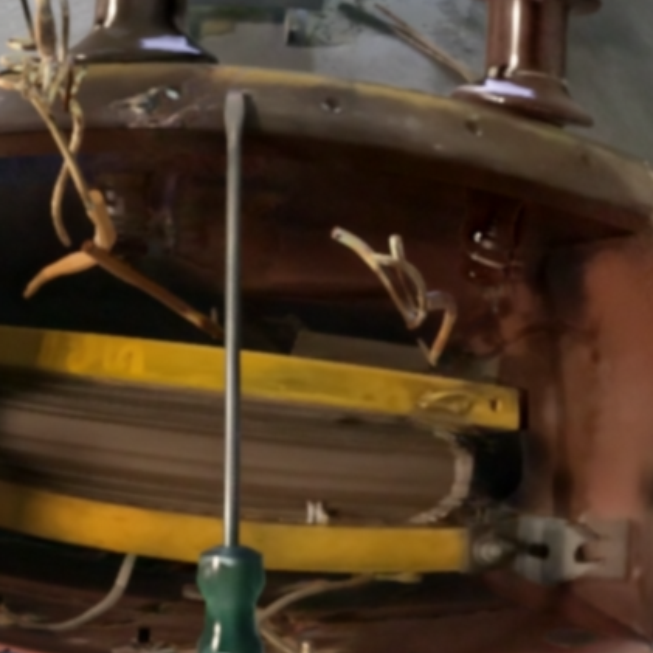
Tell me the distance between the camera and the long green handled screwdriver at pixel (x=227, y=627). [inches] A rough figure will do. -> 7
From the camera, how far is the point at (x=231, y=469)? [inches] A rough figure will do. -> 8
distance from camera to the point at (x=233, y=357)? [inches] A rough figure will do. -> 9
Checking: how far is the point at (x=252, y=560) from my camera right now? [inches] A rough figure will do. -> 7
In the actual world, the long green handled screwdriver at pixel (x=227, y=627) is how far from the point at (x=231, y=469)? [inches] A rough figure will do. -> 3
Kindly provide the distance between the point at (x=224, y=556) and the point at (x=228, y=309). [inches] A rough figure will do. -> 4
